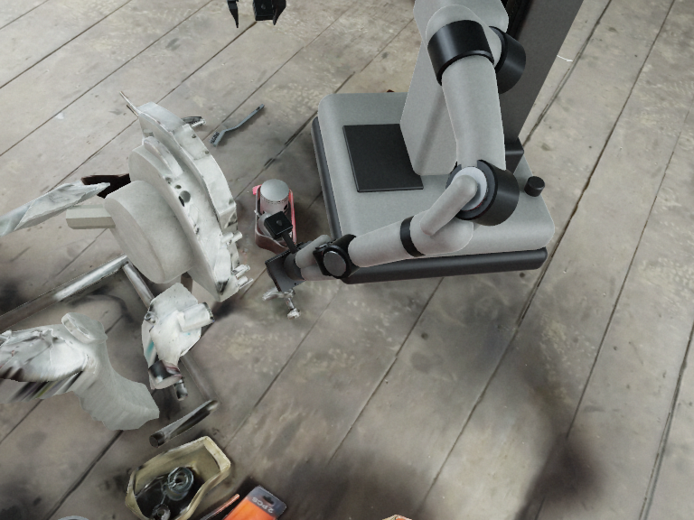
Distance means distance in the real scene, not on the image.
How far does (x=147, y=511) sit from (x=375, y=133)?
911 millimetres

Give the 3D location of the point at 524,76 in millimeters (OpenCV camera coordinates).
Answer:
(343, -355, 1215)

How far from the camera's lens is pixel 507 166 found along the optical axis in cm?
139.3

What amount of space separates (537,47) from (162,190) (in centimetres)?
72.3

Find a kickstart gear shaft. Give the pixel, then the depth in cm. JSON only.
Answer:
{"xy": [275, 293], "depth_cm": 135.8}

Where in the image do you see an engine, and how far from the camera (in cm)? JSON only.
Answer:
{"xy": [141, 206], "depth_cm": 97.6}

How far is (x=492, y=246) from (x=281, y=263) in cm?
46.7

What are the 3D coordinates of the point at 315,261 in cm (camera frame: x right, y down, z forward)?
(-5.7, 0.2, 115.0)

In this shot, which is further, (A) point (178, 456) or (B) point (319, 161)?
(B) point (319, 161)

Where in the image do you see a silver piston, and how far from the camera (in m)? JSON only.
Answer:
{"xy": [273, 190], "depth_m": 1.463}

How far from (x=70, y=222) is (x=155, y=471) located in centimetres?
47.6

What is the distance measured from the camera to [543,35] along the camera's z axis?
1140 mm

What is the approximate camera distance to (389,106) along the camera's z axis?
4.966 ft

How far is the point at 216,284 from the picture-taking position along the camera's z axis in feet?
3.345

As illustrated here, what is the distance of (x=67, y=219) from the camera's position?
3.520ft

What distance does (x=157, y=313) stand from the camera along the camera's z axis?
3.260 feet

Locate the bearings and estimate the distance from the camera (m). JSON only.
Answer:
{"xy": [170, 479], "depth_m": 1.141}

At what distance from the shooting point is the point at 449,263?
1388mm

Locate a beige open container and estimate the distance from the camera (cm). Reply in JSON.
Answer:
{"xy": [193, 453], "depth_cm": 118.2}

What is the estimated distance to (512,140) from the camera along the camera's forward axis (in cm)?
136.7

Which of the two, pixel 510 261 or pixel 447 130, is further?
pixel 510 261
